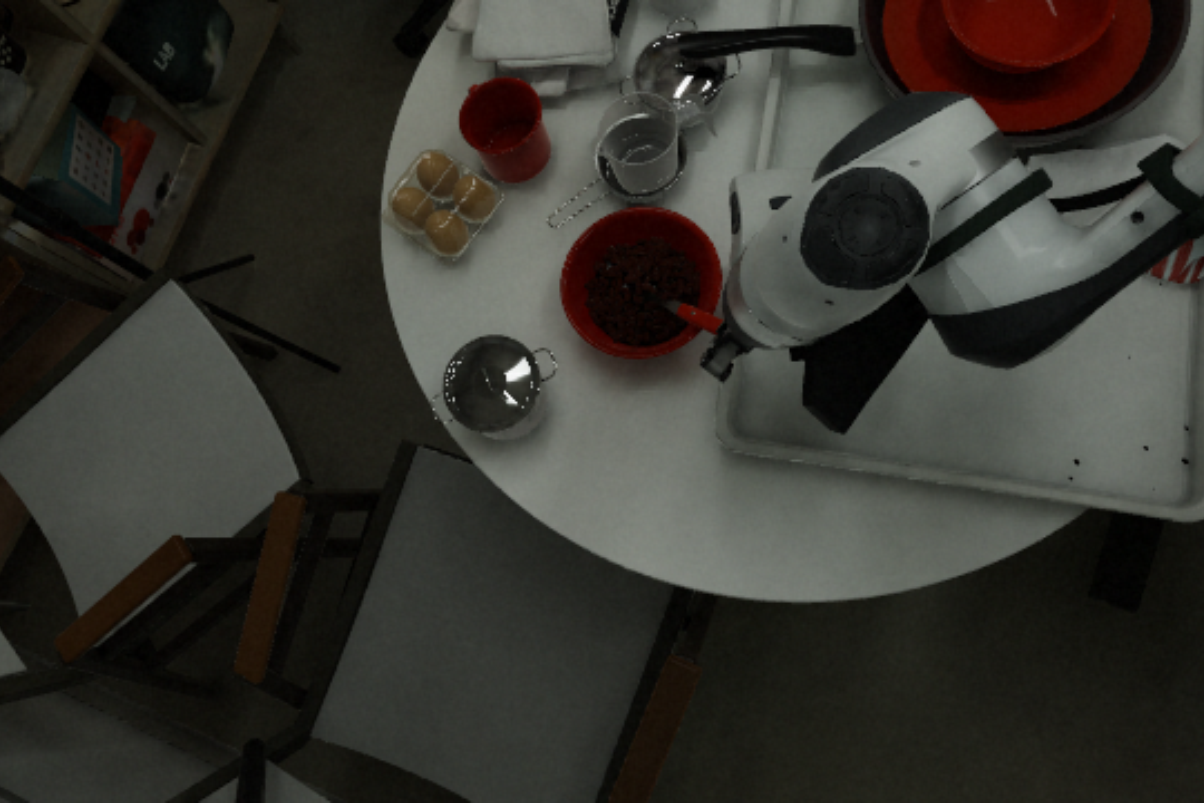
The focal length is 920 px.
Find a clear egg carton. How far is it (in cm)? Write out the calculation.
Pixel: (422, 195)
Edges: (400, 176), (480, 231)
Size in the image = √((480 - 400)² + (231 - 176)²) = 97 px
True size ≈ 10.3 cm
Distance from the camera = focal length × true size / size in the image = 920 × 10.3 / 97 = 97.7 cm
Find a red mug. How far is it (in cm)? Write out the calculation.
Pixel: (487, 121)
Edges: (490, 80), (517, 182)
Size in the image = √((517 - 490)² + (182 - 80)²) = 106 px
True size ≈ 11.0 cm
Distance from the camera = focal length × true size / size in the image = 920 × 11.0 / 106 = 95.5 cm
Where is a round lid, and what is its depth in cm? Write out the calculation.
Pixel: (476, 380)
Edges: (491, 334), (491, 432)
Size in the image = 432 - 334 = 98 px
True size ≈ 10.0 cm
Distance from the camera = focal length × true size / size in the image = 920 × 10.0 / 98 = 93.9 cm
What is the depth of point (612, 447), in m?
0.949
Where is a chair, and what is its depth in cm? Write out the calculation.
Pixel: (112, 438)
Edges: (89, 283), (89, 681)
Size in the image = 681 - 283 = 398 px
True size ≈ 58.8 cm
Distance from the camera = focal length × true size / size in the image = 920 × 58.8 / 398 = 135.9 cm
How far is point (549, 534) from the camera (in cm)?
127.2
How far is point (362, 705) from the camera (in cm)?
128.4
